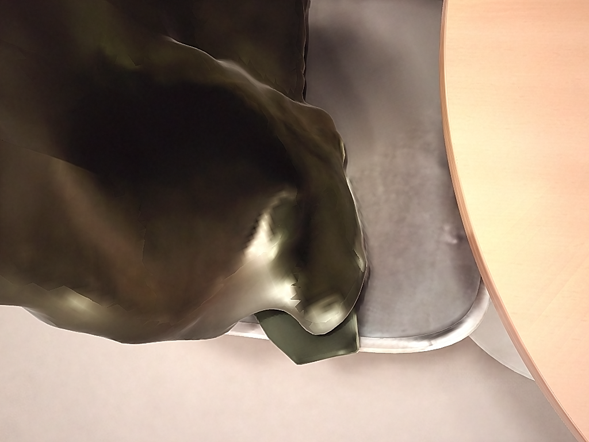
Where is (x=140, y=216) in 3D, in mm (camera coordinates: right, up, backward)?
(-135, 4, -513)

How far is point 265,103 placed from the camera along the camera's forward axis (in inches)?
22.21

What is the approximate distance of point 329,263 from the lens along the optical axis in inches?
23.14

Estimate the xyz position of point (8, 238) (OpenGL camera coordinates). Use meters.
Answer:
(-0.199, -0.012, -0.408)

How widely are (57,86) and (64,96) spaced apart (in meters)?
0.010

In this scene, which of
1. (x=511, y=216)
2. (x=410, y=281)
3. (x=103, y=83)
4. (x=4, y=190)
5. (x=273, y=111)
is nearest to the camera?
(x=511, y=216)

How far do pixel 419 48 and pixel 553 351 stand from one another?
43.4 cm

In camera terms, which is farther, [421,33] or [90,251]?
[421,33]

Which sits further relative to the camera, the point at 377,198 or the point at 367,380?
the point at 367,380

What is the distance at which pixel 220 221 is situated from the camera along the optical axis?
532mm

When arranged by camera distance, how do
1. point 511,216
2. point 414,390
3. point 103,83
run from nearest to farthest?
point 511,216
point 103,83
point 414,390

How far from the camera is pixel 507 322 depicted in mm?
378

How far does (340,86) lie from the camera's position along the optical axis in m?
0.699

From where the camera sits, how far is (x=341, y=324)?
640 mm

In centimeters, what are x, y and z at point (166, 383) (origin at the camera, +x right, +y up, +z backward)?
(-25.2, -32.0, -115.5)

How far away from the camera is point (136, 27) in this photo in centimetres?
53.8

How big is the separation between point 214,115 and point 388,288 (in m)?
0.272

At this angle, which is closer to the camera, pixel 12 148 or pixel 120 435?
pixel 12 148

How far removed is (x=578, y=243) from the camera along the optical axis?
14.59 inches

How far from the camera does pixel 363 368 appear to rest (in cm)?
111.8

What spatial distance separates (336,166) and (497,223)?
0.258 metres

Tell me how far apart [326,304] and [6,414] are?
90.6 centimetres

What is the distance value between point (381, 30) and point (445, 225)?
243mm
